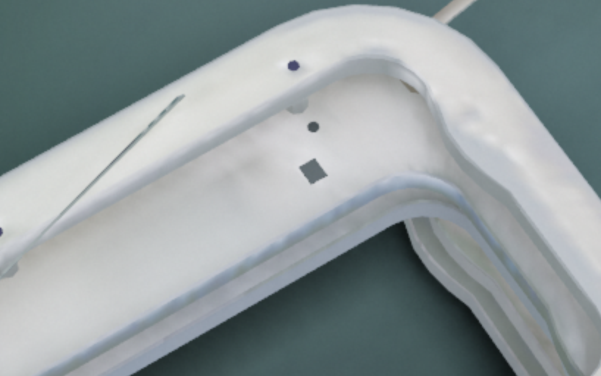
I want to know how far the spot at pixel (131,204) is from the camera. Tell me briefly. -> 0.394 m.
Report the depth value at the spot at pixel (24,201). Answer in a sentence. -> The depth is 0.383 m.
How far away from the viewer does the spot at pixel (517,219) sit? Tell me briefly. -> Around 0.383 m.
